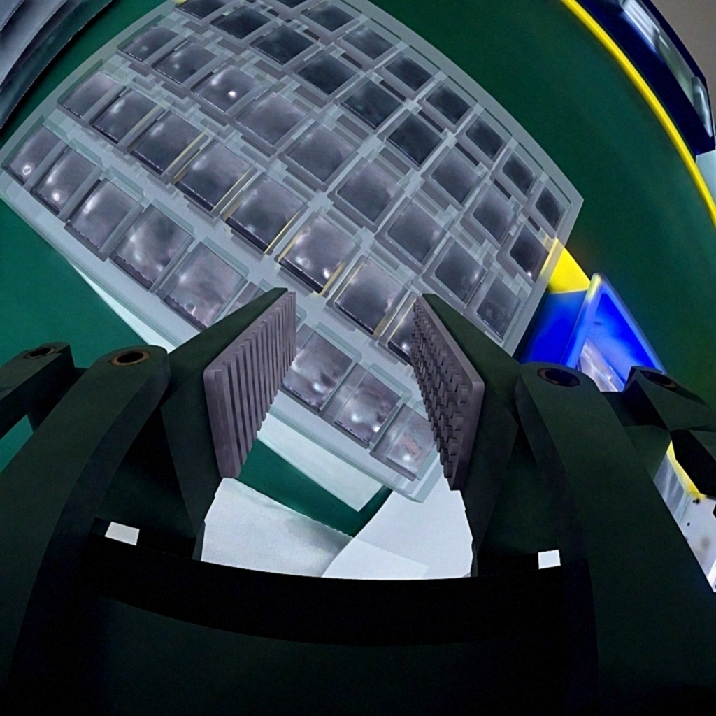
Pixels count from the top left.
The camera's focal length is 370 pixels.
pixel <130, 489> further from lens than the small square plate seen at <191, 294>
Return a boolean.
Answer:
False
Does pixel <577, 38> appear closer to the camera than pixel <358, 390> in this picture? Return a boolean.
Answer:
False
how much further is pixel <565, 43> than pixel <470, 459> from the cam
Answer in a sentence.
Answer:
The difference in camera distance, pixel <565, 43> minus pixel <470, 459>, is 207 mm.
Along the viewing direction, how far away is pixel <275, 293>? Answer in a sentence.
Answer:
Pixel <275, 293> lies at roughly 108 mm from the camera.
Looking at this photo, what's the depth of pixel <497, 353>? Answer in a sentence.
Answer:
Pixel <497, 353> is at a depth of 65 mm.
